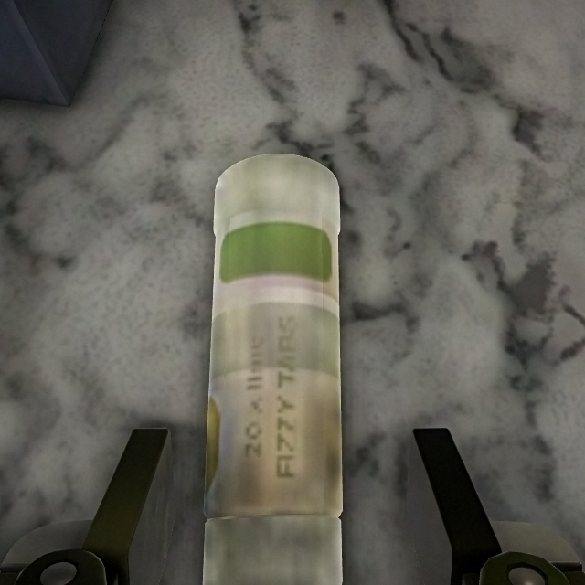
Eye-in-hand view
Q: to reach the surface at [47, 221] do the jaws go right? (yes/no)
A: No
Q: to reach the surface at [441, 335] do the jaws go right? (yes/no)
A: Yes
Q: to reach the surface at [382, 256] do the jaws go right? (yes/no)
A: Yes
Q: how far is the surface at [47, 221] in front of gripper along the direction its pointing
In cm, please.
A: About 5.8 cm, forward only.
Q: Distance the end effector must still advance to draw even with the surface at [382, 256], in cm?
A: 5.1 cm more.
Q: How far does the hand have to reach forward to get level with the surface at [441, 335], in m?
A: 0.037 m more.
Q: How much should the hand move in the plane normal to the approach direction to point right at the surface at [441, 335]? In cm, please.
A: Shift 3.7 cm right and 1.3 cm up.
